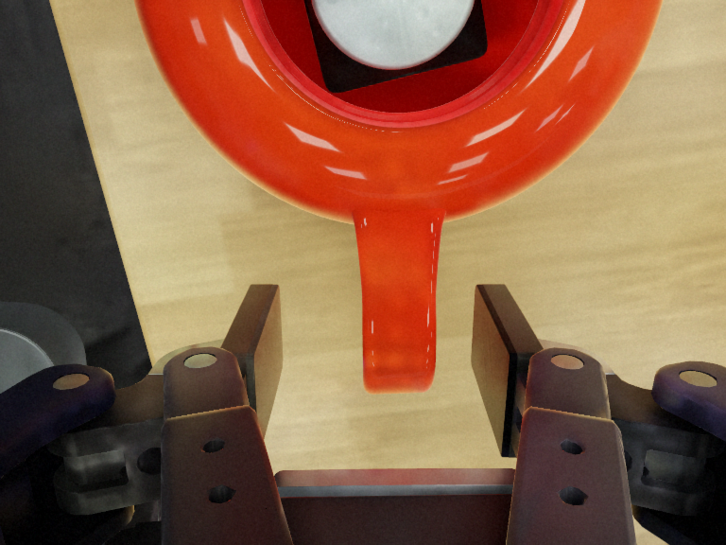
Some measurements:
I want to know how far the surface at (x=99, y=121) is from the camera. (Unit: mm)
185 millimetres
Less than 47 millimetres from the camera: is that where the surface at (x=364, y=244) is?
no
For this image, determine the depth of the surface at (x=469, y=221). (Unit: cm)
19.6 centimetres
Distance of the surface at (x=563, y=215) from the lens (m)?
0.195 metres
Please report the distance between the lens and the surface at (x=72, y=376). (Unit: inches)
3.7 inches
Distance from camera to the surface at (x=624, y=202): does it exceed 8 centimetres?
yes
